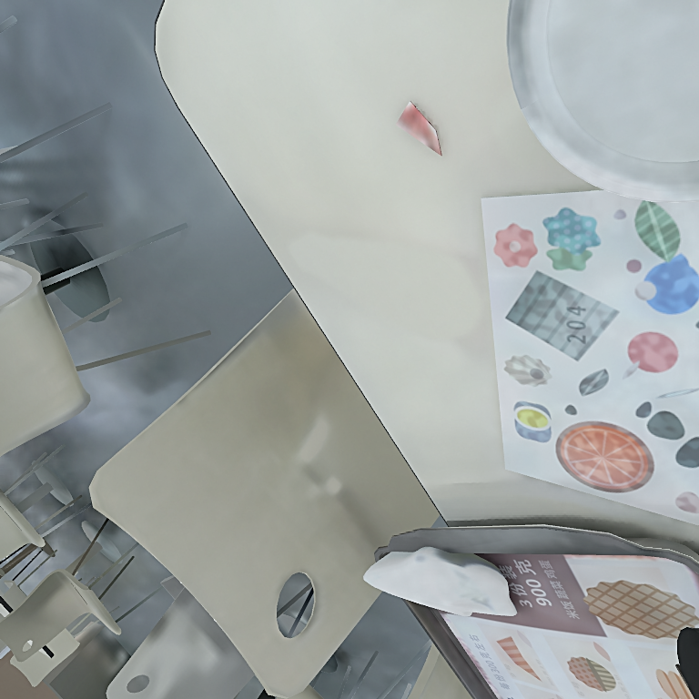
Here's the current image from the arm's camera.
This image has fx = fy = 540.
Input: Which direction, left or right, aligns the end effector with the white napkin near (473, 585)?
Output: right
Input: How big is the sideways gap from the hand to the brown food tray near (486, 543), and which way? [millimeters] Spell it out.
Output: right one hundred nine millimetres
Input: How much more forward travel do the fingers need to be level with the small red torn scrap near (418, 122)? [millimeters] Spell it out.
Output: two hundred fifty-one millimetres
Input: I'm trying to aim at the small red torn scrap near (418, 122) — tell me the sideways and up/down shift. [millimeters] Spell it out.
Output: right forty millimetres and up one hundred two millimetres
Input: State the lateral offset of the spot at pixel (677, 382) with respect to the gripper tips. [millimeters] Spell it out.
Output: right one hundred eighty-one millimetres
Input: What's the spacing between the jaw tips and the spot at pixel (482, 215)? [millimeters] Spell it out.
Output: two hundred sixty-five millimetres
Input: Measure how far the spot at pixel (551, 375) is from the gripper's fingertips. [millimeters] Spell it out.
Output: two hundred eighty-nine millimetres
